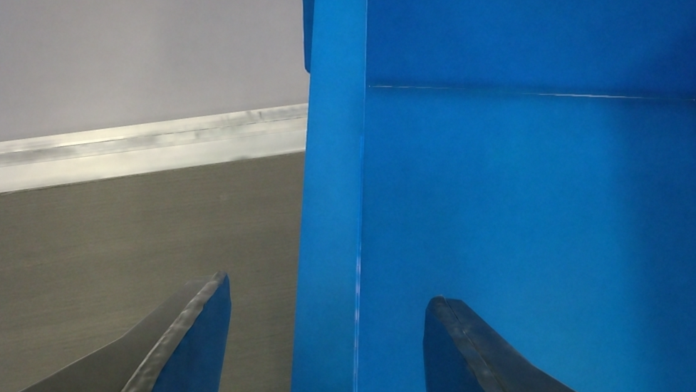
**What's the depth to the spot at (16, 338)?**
36.4 cm

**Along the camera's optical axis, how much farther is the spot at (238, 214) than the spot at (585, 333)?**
14.2 cm

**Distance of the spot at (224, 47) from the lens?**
40.1 cm

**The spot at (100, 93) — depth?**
41.6 cm

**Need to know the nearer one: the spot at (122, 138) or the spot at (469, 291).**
the spot at (469, 291)

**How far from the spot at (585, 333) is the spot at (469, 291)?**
3.8 cm

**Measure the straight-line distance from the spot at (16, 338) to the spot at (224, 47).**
16.7 cm

